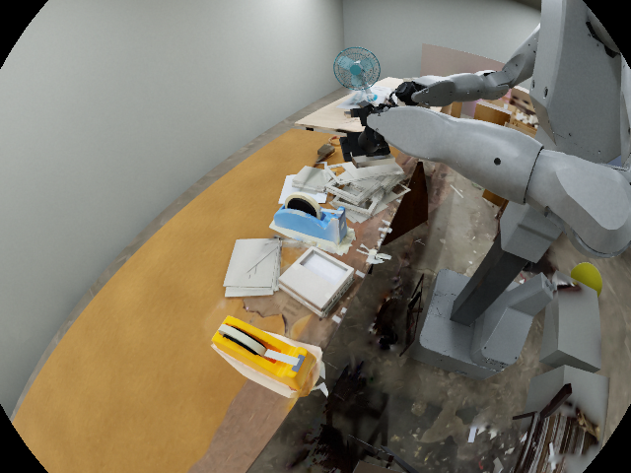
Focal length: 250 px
Work out how far the yellow tape dispenser near (298,374) is from the camera's viewpoint. Answer in cm.

Approx. 33.8 centimeters.

Between the point at (462,373) and the grey card sheet near (253,268), which is nearer the lens?

The grey card sheet near (253,268).

Could you estimate how far the shallow white box near (314,274) is from the camera? Answer in cm.

Approx. 52.7 centimeters.

Which object, the blue tape dispenser near (315,234) or the point at (229,356), has more distance to the camera?

The blue tape dispenser near (315,234).

Checking: how far is the point at (492,229) from my camera right now? Answer in cm.

Approx. 176.8 centimeters.

Estimate the real-world distance between the shallow white box near (314,274) and the yellow tape dispenser near (298,374). Answer in cm.

Approx. 23.1 centimeters.

